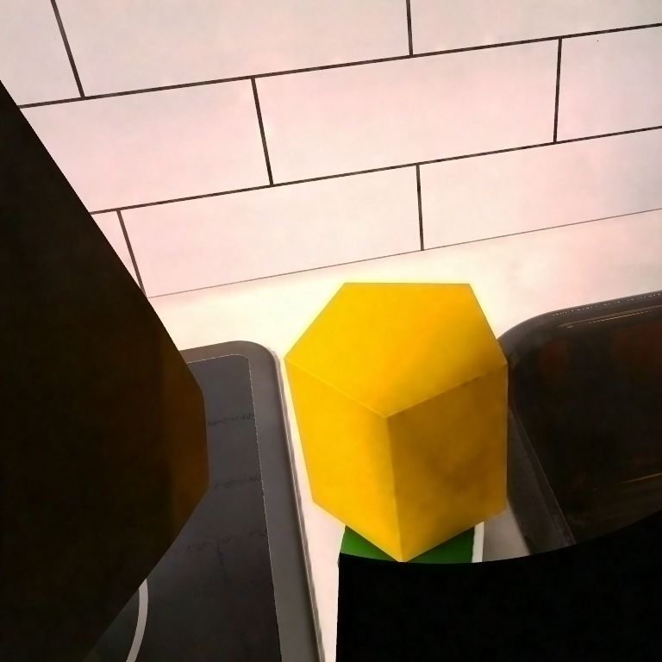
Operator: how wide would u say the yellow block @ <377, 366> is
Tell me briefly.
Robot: 1.6 in wide.
